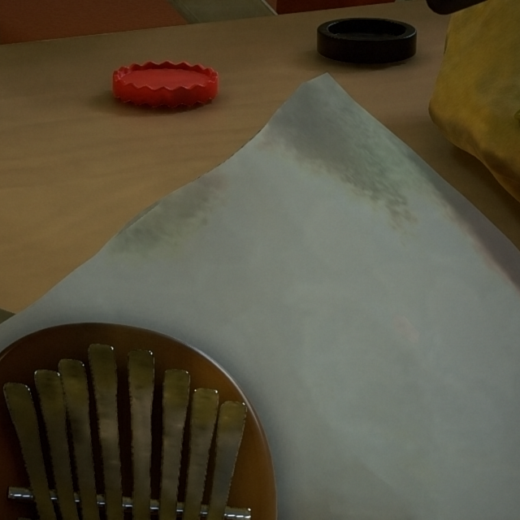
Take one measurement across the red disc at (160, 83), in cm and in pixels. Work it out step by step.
True span ≈ 3.2 cm
Endpoints: (112, 83), (218, 83)
Span in pixels = 218 − 112 = 106 px
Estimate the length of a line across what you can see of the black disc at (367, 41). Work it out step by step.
True span ≈ 3.1 cm
Endpoints: (317, 41), (416, 41)
Span in pixels = 416 − 317 = 99 px
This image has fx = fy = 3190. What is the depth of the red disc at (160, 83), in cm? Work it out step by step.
Depth = focal length × true span / span in pixels = 3190 × 3.2 / 106 = 96.3 cm
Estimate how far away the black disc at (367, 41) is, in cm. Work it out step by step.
Depth = focal length × true span / span in pixels = 3190 × 3.1 / 99 = 99.9 cm
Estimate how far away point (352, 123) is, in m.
0.606
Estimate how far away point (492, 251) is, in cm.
60.0
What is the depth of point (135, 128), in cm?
92.1
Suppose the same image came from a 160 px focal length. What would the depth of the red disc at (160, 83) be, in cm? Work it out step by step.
Depth = focal length × true span / span in pixels = 160 × 3.2 / 106 = 4.8 cm
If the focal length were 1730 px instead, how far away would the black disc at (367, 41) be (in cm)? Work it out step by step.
Depth = focal length × true span / span in pixels = 1730 × 3.1 / 99 = 54.2 cm
